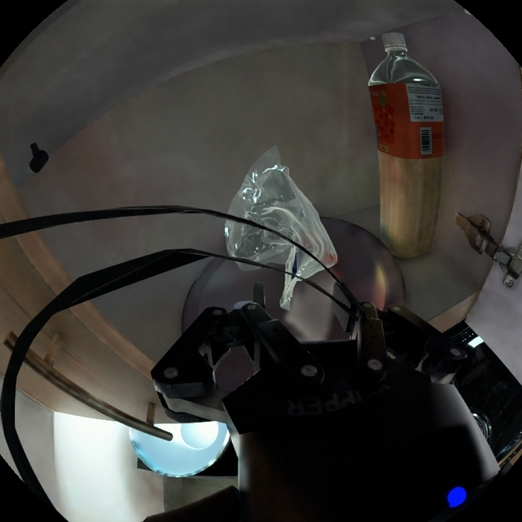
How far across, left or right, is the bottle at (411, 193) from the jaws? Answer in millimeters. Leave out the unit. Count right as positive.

152

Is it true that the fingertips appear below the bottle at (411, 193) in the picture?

Yes

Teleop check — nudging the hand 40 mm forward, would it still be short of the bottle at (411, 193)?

Yes

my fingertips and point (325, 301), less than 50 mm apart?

No

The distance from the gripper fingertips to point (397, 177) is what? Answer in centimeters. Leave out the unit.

19.1

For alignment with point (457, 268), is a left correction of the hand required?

No

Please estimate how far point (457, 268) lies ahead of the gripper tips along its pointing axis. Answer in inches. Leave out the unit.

2.5

